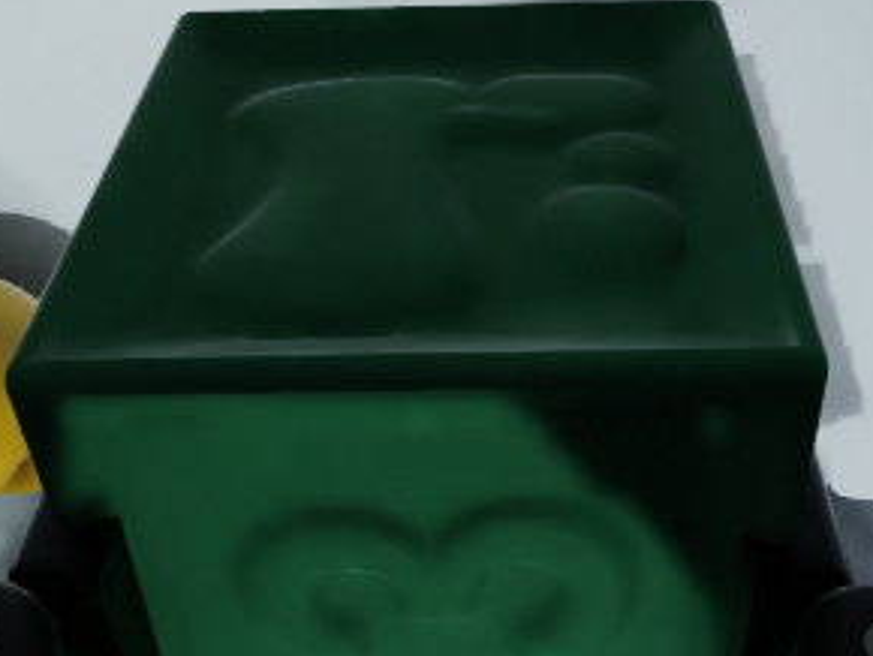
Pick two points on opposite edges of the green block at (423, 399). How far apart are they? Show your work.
Actual size ≈ 5.4 cm
Endpoints: (12, 406), (824, 393)
Size in pixels = √((824 − 12)² + (406 − 393)²) = 812 px
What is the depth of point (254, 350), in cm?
8.1
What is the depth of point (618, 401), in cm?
8.2
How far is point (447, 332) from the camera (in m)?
0.085
